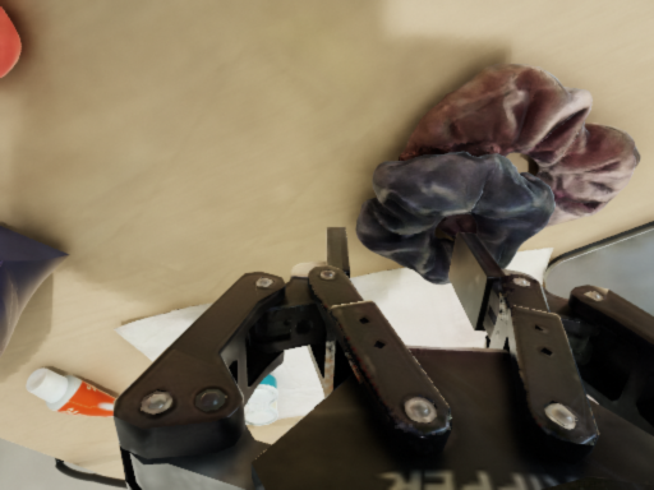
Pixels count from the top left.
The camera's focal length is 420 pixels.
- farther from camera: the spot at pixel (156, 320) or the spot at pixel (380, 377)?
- The spot at pixel (156, 320).
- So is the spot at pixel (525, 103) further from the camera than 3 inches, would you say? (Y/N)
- Y.
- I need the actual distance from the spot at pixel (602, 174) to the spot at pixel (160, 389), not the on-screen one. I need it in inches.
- Around 8.4 inches.
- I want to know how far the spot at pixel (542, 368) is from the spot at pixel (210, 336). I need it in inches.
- Around 2.8 inches.
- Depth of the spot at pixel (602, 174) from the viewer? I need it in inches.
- Around 8.0 inches.
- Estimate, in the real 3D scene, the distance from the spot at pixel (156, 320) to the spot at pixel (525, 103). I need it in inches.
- Around 9.4 inches.
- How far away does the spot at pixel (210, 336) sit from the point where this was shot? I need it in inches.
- Around 3.8 inches.
